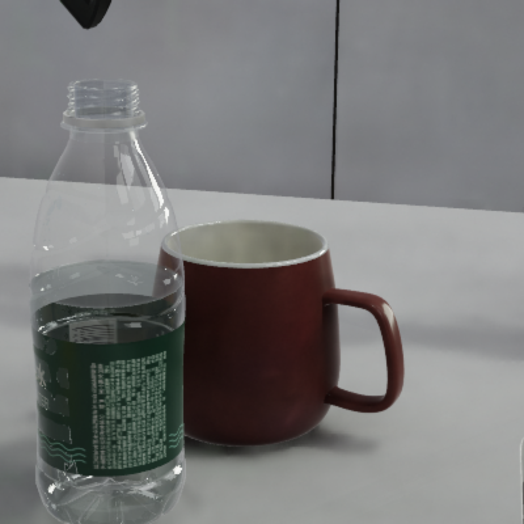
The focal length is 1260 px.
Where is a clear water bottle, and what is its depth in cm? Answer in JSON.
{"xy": [136, 307], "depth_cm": 47.0}
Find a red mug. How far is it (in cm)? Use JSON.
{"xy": [258, 387], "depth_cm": 55.9}
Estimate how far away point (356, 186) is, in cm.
106.0
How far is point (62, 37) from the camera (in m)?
1.063
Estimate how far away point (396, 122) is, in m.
1.044
